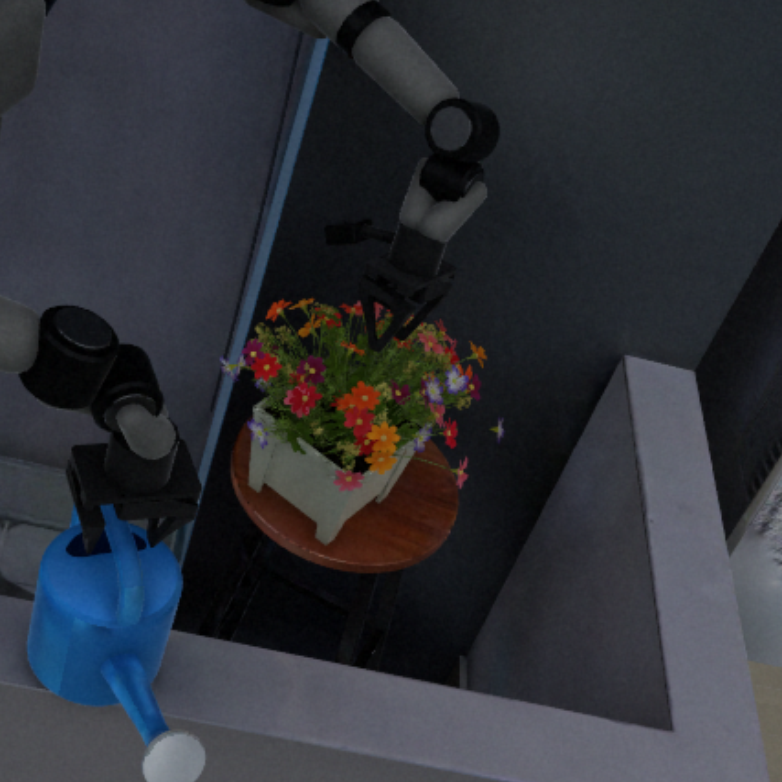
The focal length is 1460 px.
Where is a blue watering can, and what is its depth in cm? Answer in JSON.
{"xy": [112, 625], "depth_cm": 130.1}
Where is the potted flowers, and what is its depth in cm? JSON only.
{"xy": [356, 427], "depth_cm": 162.4}
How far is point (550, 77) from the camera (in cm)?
172.1
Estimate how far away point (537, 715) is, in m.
1.52
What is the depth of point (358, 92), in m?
1.75
